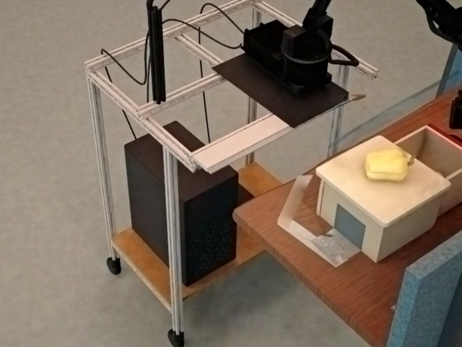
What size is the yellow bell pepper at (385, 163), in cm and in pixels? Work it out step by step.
Physical span ~ 6.7 cm
Edges: (365, 162), (409, 165)
Span in the image = sqrt((409 - 365)**2 + (165 - 162)**2) = 44 px
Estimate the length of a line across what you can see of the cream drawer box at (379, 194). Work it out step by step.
Physical span ~ 18.9 cm
Edges: (334, 157), (424, 232)
Span in the image = sqrt((424 - 334)**2 + (232 - 157)**2) = 117 px
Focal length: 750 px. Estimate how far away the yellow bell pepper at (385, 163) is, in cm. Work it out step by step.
Distance = focal length * physical span / span in the image = 750 * 6.7 / 44 = 114.2 cm
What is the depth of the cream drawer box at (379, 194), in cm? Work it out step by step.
Distance = focal length * physical span / span in the image = 750 * 18.9 / 117 = 121.2 cm
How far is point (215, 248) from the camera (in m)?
1.83
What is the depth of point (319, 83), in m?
1.49
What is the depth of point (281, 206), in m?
1.29
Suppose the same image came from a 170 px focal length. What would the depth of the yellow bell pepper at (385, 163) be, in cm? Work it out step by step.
Distance = focal length * physical span / span in the image = 170 * 6.7 / 44 = 25.9 cm
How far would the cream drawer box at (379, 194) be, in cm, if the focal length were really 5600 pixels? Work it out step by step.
Distance = focal length * physical span / span in the image = 5600 * 18.9 / 117 = 904.6 cm
